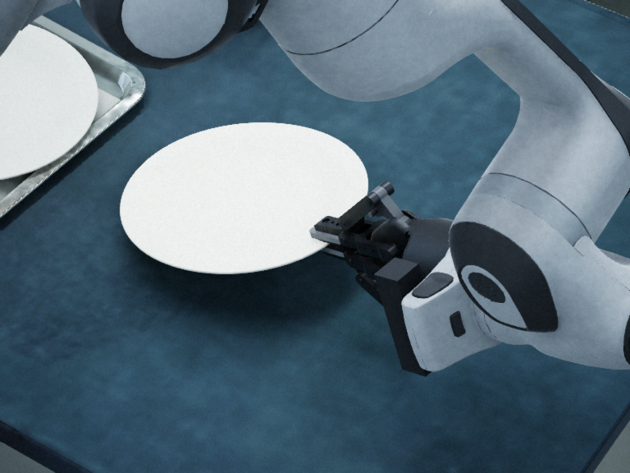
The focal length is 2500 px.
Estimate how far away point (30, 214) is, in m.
2.154
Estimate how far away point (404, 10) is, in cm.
164.1
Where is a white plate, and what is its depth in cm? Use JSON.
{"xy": [260, 208], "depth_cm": 212.1}
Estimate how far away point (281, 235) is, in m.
2.089
